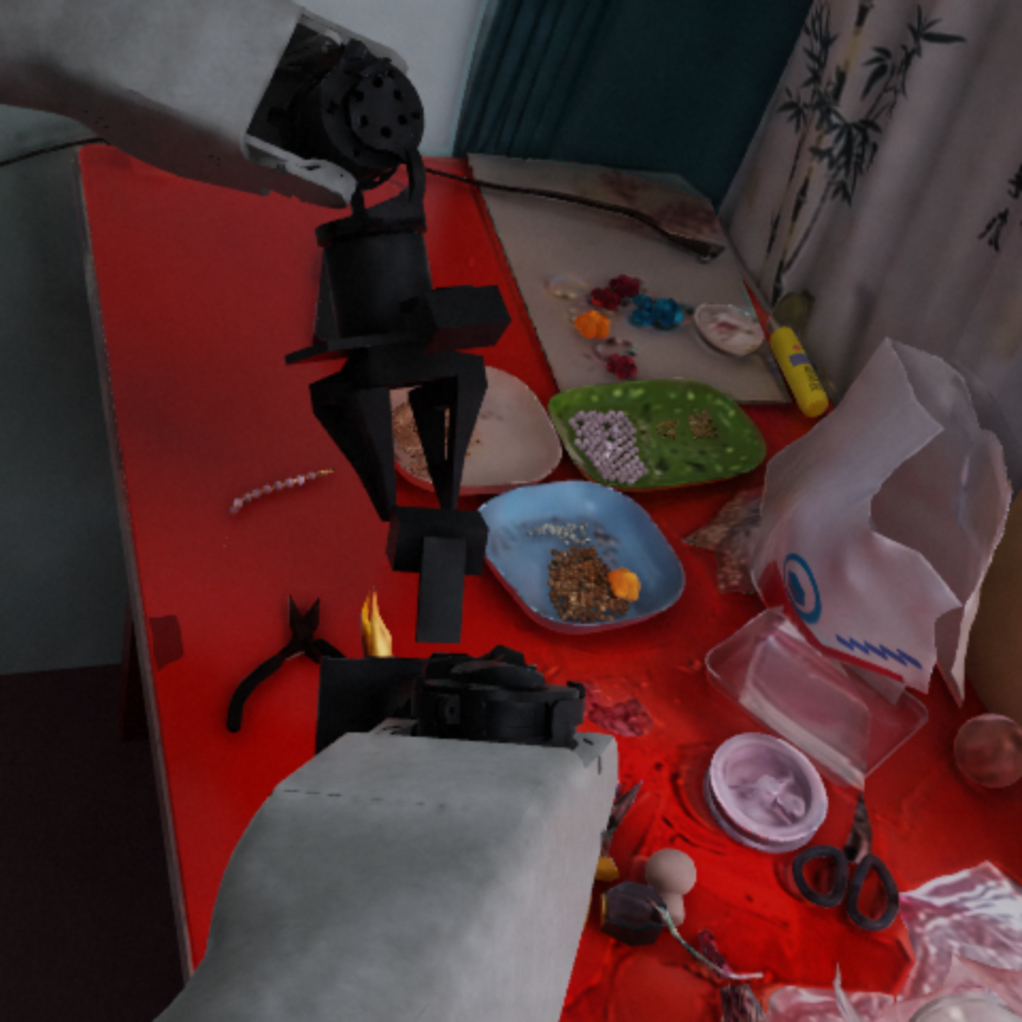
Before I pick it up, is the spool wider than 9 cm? no
